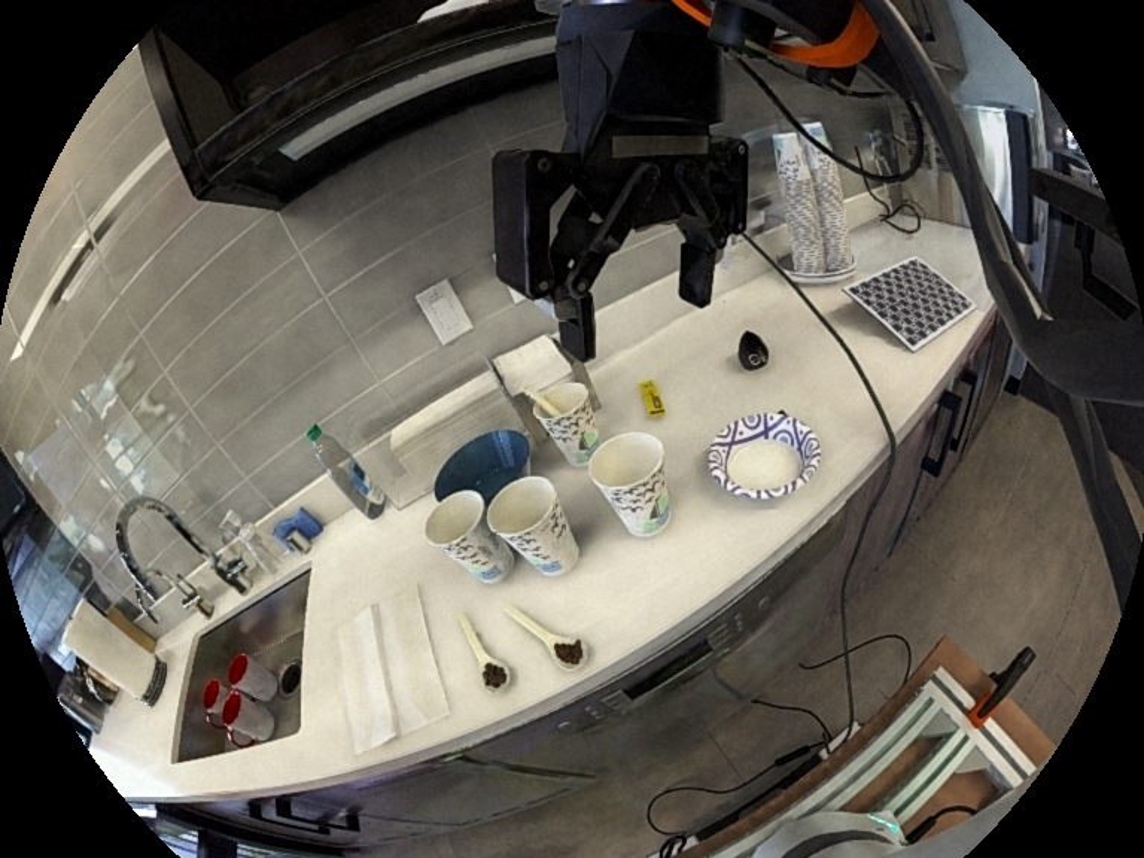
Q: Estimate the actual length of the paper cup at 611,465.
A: 13.0 centimetres.
